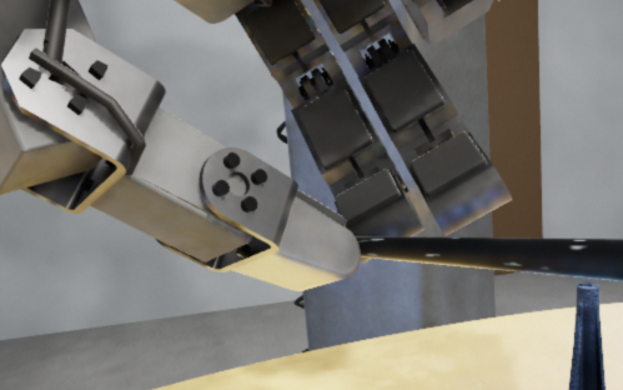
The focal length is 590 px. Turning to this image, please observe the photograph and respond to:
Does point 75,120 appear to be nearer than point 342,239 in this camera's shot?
Yes

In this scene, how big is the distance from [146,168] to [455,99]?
0.378m

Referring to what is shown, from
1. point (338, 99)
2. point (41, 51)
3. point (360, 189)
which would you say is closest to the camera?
point (41, 51)

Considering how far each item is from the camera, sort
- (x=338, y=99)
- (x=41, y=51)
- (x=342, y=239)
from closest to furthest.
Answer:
(x=41, y=51)
(x=342, y=239)
(x=338, y=99)

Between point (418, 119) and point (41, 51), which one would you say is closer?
point (41, 51)

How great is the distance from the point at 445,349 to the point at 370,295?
23.2 centimetres

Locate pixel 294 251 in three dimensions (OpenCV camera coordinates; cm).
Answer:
(-0.4, 1.5, 15.8)

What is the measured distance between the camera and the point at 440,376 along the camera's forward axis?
243mm

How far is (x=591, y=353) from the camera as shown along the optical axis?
0.546 feet

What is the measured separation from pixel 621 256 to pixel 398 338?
0.587ft

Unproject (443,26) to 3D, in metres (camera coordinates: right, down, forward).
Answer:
(0.043, -0.055, 0.191)

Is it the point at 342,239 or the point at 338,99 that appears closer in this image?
the point at 342,239

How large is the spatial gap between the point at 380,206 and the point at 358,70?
71 mm

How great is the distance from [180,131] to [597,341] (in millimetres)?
129

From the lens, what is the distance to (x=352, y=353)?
0.273m

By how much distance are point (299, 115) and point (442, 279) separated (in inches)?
11.31

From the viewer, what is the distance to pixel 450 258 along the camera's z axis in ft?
0.483

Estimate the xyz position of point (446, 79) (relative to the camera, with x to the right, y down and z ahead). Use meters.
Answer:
(0.107, -0.091, 0.461)

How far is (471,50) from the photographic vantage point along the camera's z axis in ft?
1.631

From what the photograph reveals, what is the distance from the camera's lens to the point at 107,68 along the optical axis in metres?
0.133

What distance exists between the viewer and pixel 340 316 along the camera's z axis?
52.3 cm

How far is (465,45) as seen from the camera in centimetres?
48.6

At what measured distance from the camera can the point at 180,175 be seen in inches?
5.62
